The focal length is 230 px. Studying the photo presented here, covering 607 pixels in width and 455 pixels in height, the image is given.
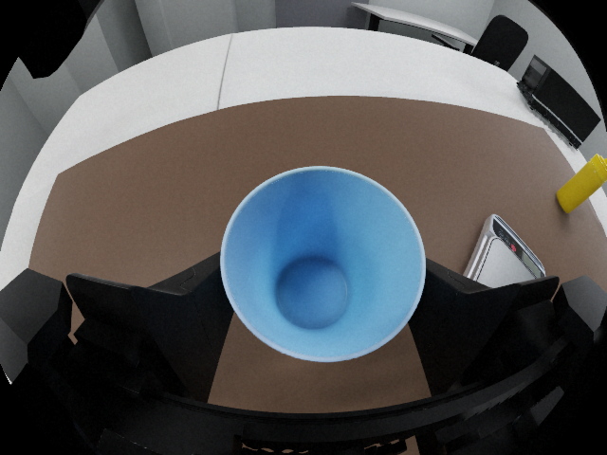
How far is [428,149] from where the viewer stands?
1.090ft

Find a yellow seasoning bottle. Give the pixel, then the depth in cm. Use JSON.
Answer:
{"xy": [561, 194], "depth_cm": 29.3}

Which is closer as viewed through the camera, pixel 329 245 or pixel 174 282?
pixel 174 282

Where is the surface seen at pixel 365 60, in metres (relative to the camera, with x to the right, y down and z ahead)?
(0.174, -0.470, 0.508)

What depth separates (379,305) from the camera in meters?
0.097

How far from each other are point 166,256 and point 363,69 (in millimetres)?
586

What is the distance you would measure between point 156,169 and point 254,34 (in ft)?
2.312

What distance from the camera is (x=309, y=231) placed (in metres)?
0.134

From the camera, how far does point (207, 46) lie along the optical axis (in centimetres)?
58.3

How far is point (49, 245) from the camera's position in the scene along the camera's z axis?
0.796 ft

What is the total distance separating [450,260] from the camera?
24.5cm

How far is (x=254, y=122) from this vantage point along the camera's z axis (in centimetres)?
34.3

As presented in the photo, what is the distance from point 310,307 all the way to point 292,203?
0.243 ft

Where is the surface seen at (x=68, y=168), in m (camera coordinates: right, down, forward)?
(-0.575, -0.145, 0.336)

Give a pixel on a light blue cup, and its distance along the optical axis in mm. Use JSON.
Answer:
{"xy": [303, 230], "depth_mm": 132}

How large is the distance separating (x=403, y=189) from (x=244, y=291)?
0.271 m

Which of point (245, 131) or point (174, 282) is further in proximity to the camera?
point (245, 131)

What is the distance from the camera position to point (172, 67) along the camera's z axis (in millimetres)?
518

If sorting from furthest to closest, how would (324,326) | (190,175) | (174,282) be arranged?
(190,175), (324,326), (174,282)
